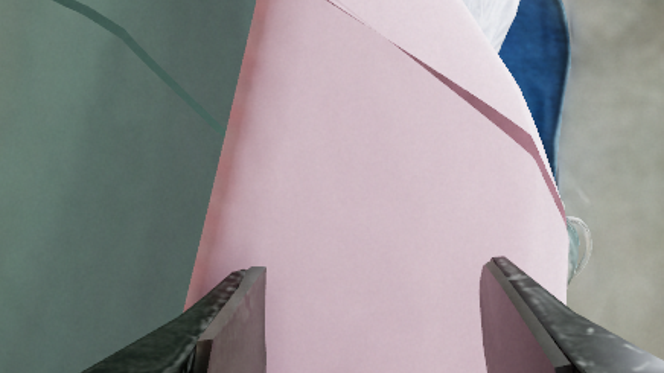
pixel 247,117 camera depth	14.0 cm
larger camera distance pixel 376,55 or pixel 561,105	pixel 561,105
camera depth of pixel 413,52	18.1 cm
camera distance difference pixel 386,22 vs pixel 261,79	3.2 cm
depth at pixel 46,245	18.0 cm
